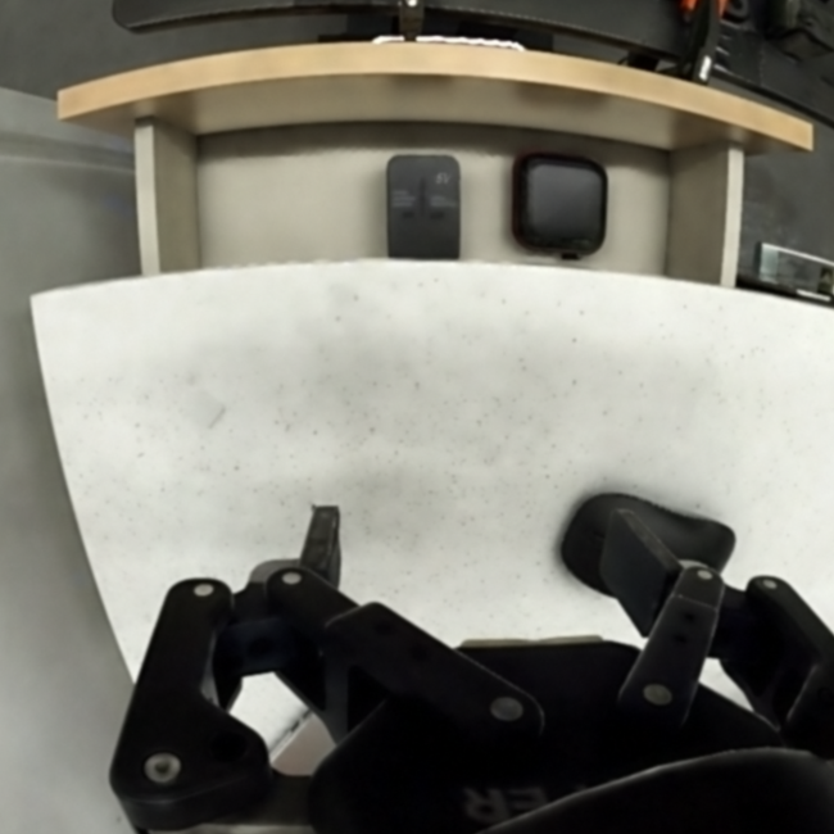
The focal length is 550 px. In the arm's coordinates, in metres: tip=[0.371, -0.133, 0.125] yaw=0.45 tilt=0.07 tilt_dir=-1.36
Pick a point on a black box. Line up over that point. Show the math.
Black box: at (424, 199)
Spot straight below the gripper: (441, 417)
Error right in the image ≈ -0.005 m
Error up in the image ≈ 0.111 m
Image right, in the arm's axes = (cos(yaw), sin(yaw)) = (cos(0.45), sin(0.45)) = (0.900, 0.435)
Image up, in the arm's axes = (-sin(yaw), cos(yaw)) = (-0.435, 0.900)
Move = error right × image right + error up × image up = -0.005 × (0.900, 0.435) + 0.111 × (-0.435, 0.900) = (-0.053, 0.098) m
Goal = tip + move = (0.371, -0.133) + (-0.053, 0.098) = (0.318, -0.035) m
Length of the move = √((-0.053)² + 0.098²) = 0.111 m
Lined up before the move (within 0.02 m)? 0.111 ≥ 0.02, so no
